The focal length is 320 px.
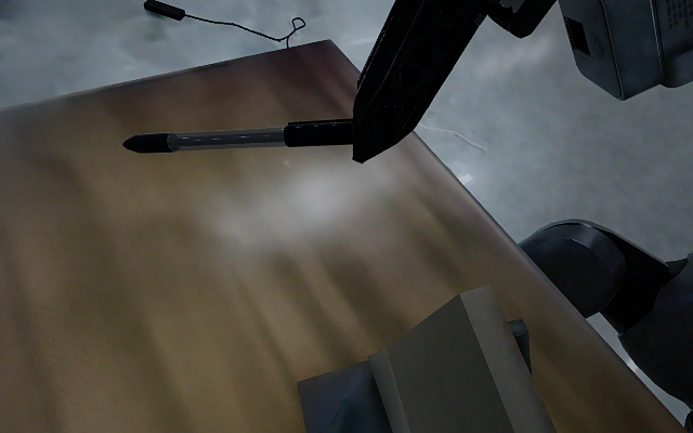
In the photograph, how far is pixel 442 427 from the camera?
2.39 inches

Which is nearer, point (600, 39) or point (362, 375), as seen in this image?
point (600, 39)

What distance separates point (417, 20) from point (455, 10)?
1.2cm

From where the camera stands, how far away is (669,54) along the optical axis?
10.3 centimetres

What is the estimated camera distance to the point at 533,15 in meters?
0.104

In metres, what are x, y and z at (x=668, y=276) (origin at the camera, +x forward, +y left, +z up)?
(0.301, -0.303, -0.056)

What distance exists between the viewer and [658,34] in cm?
10.1

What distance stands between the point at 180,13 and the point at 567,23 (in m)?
1.731

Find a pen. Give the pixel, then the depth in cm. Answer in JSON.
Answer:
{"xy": [216, 141], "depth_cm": 16.4}

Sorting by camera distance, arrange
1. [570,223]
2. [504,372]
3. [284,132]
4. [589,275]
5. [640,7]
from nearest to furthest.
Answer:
[504,372], [640,7], [284,132], [589,275], [570,223]

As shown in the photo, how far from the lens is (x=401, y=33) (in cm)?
11.3

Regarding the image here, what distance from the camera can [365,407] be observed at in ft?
0.548

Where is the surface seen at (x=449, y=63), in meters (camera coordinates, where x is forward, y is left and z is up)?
(0.119, -0.038, 0.057)

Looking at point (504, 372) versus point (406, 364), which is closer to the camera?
point (504, 372)

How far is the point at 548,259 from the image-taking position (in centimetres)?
32.0

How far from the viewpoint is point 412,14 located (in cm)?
10.9

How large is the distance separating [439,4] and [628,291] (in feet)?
1.186

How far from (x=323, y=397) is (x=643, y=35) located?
0.641 feet
